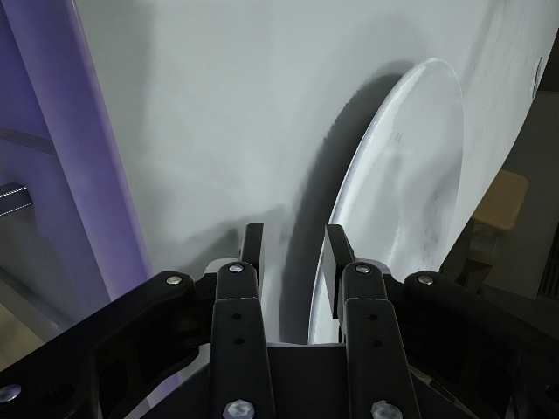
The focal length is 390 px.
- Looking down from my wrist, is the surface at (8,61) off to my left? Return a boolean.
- true
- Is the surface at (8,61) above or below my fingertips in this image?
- above
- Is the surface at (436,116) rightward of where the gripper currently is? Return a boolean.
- true
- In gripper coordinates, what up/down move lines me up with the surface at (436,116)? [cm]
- 3.1 cm up
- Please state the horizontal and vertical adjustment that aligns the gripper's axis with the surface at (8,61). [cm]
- 11.7 cm left and 7.3 cm up
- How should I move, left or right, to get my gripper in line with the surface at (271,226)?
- left
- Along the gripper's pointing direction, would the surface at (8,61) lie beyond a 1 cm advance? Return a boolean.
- true
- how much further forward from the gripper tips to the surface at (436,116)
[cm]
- 16.9 cm
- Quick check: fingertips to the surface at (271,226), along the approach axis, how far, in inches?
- 0.9 in
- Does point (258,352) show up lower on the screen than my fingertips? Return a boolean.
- true
